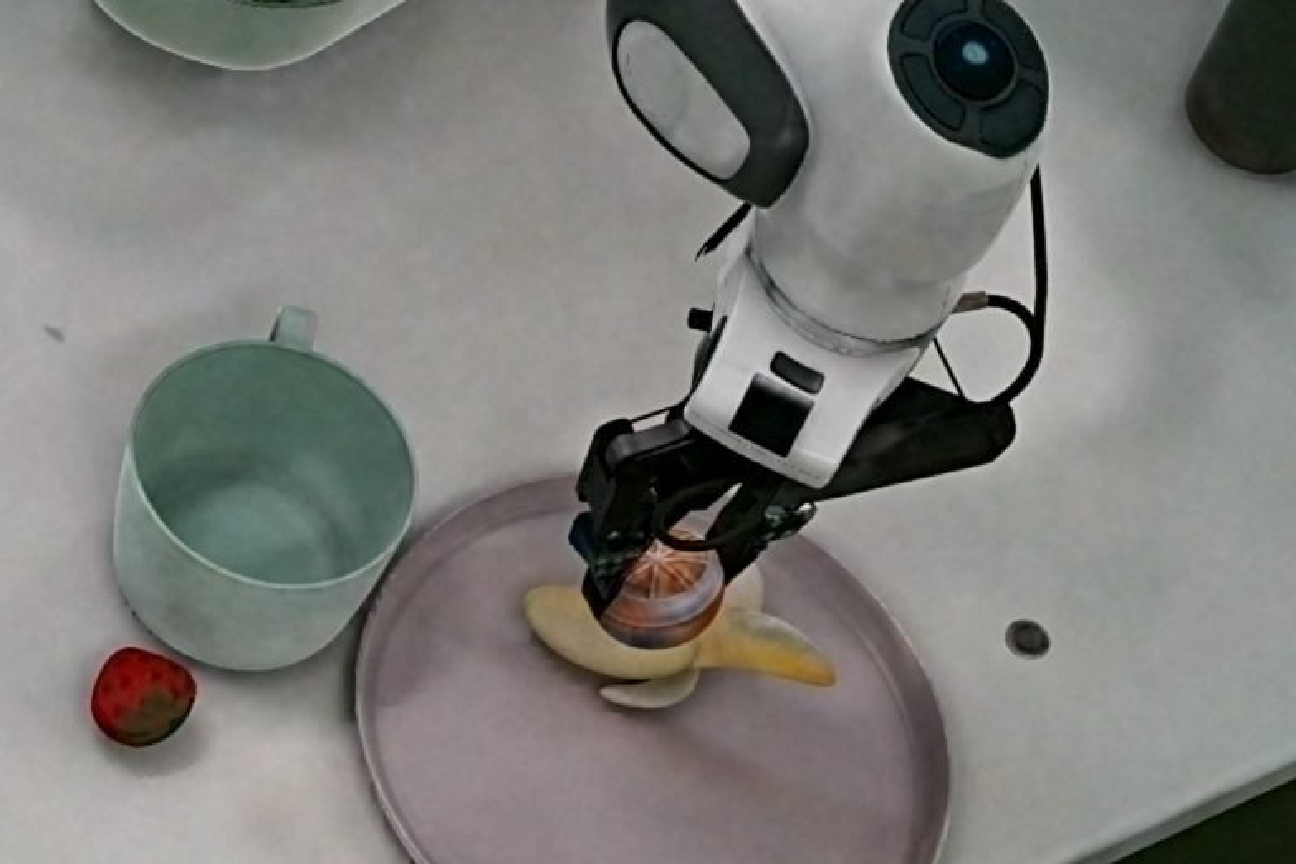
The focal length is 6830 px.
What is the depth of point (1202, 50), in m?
3.281
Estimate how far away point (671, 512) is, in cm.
280.7
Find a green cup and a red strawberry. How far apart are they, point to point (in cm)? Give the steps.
Green cup: pixel (321, 459), depth ≈ 298.2 cm
Red strawberry: pixel (143, 691), depth ≈ 288.1 cm
Gap across the image ≈ 12.3 cm
Depth gap = 298.2 − 288.1 = 10.1 cm
Total distance = √(gap across the image² + depth gap²) = √(12.3² + 10.1²) = 15.9 cm
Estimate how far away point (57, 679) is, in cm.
291.8
